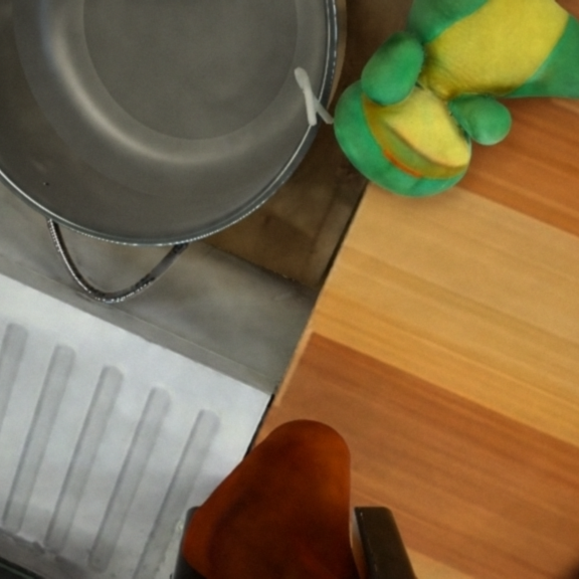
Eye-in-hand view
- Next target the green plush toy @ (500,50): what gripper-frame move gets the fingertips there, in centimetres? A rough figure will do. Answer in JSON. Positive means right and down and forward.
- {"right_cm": 5, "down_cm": -10, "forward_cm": 5}
